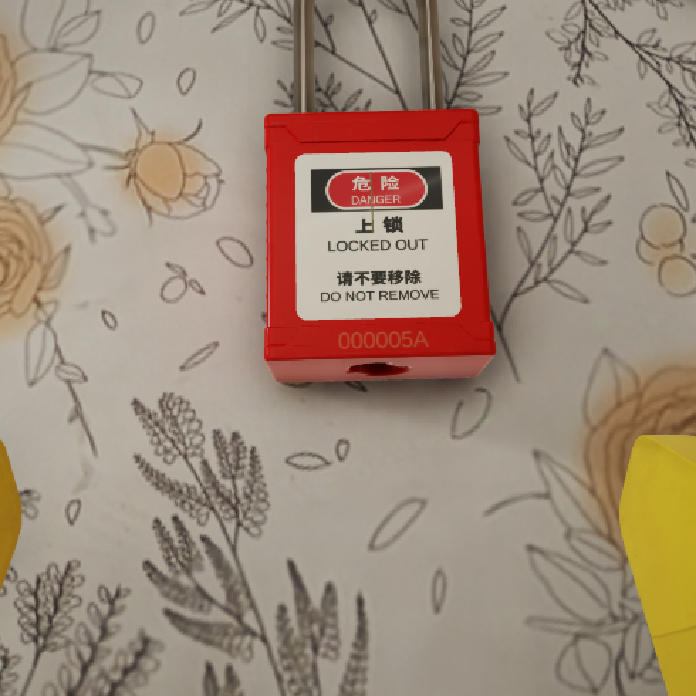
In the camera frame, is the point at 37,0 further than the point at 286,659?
Yes

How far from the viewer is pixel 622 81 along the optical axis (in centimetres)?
15.7

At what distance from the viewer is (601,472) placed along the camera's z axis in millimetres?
138

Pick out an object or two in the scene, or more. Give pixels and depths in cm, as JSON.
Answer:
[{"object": "red padlock", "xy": [357, 257], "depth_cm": 12.7}]

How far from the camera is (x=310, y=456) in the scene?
0.139 m

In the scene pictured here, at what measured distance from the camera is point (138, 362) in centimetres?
14.3

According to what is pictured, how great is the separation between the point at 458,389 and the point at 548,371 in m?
0.018

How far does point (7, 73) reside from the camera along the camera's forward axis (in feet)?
0.519

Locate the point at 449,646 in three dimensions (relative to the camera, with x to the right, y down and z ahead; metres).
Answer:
(0.018, 0.052, 0.131)

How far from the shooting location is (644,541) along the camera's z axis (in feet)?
0.288

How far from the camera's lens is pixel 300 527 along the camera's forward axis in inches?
5.36

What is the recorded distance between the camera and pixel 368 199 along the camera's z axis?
0.129 metres

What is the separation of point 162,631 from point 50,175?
9.2cm

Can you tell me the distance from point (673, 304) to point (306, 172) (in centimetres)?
7.6

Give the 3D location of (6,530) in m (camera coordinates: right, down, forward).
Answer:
(-0.042, 0.022, 0.091)

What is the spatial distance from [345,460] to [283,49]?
0.288 ft
